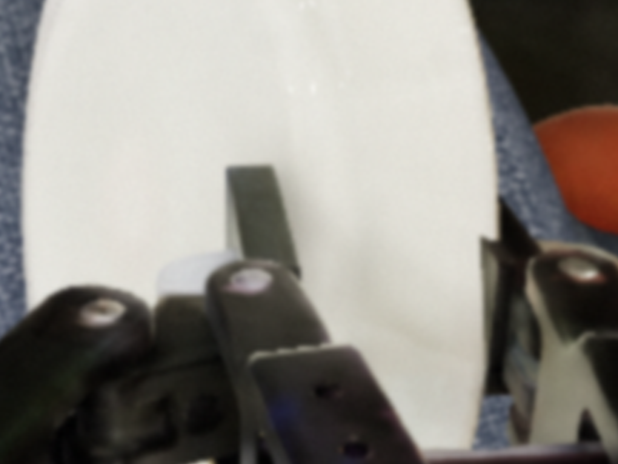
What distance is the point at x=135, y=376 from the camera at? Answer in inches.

Approximately 4.8 inches.

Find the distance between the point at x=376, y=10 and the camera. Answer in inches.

Approximately 6.4 inches.

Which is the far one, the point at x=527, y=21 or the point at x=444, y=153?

The point at x=527, y=21.

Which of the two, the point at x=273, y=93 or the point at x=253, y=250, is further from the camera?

The point at x=273, y=93.

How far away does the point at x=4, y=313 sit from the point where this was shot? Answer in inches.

Approximately 12.1 inches.

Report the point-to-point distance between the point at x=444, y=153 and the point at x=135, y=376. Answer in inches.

Approximately 2.3 inches.

